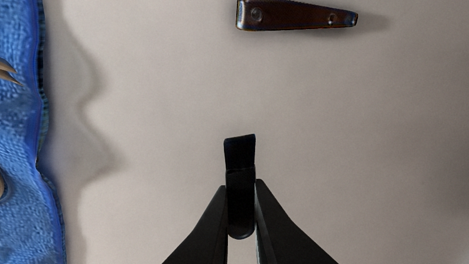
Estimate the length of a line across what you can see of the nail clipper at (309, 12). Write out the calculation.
Real span ≈ 5.0 cm
Opposite edges: (236, 12), (356, 12)
Span in pixels = 356 - 236 = 120 px
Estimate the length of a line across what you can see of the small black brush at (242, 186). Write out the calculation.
Real span ≈ 1.1 cm
Opposite edges: (225, 187), (254, 186)
Span in pixels = sqrt((254 - 225)^2 + (187 - 186)^2) = 29 px
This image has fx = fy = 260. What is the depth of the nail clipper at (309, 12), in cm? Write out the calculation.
Distance = focal length * real span / span in pixels = 260 * 5.0 / 120 = 10.8 cm
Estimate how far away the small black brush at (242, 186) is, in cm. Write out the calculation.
Distance = focal length * real span / span in pixels = 260 * 1.1 / 29 = 9.9 cm
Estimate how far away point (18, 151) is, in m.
0.128
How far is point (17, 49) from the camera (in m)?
0.111
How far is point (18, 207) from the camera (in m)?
0.151
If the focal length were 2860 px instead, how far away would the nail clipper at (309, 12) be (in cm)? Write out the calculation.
Distance = focal length * real span / span in pixels = 2860 * 5.0 / 120 = 119.2 cm
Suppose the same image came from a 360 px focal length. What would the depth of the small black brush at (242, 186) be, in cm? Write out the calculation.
Distance = focal length * real span / span in pixels = 360 * 1.1 / 29 = 13.7 cm
